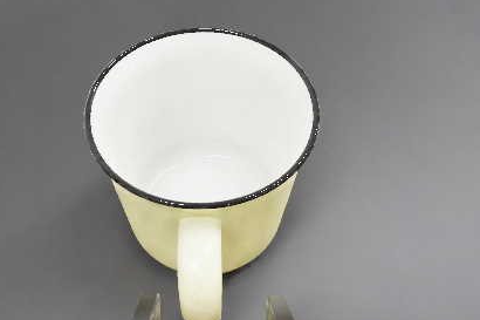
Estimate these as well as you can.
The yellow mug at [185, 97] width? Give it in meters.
It's about 0.092 m across.
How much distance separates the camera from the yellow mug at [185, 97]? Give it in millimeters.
Roughly 238 mm from the viewpoint.
